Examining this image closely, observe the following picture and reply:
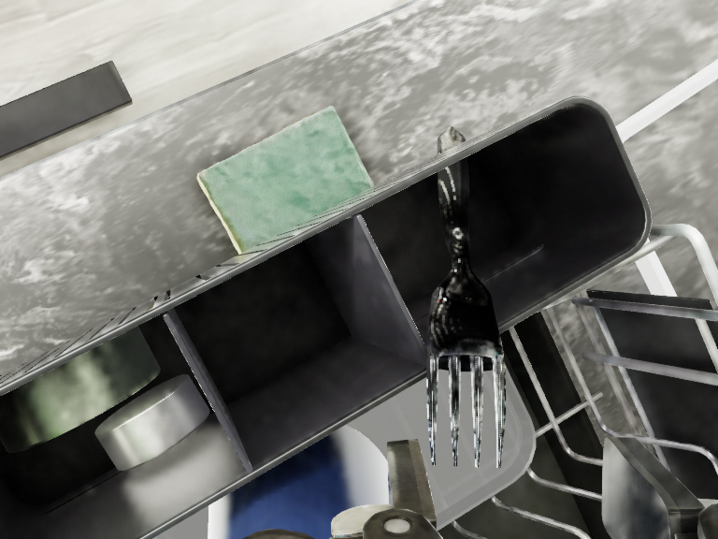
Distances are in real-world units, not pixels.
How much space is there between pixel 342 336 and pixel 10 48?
3.439 feet

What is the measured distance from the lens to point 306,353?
1.066 feet

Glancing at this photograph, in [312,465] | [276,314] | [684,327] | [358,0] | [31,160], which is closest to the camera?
[312,465]

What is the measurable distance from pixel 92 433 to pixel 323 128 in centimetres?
18.4

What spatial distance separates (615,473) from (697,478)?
21.6cm

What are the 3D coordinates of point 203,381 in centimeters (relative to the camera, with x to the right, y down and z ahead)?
(-4.7, 3.4, 21.5)

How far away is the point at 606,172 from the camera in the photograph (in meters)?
0.27

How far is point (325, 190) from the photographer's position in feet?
1.21

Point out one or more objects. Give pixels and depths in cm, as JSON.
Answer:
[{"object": "fork", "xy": [454, 303], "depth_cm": 24.2}, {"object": "short silver cylinder", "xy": [178, 407], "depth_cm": 27.4}]

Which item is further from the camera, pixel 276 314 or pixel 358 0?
pixel 358 0

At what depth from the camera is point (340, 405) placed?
24.0cm

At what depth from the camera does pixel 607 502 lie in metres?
0.16

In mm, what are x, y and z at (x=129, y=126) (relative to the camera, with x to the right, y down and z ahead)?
(-116, -72, 359)

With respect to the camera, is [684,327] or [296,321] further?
[296,321]

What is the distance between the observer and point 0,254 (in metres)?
0.34

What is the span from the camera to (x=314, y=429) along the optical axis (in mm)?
229

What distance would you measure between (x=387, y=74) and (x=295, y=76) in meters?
0.05

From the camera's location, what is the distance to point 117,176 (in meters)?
0.36
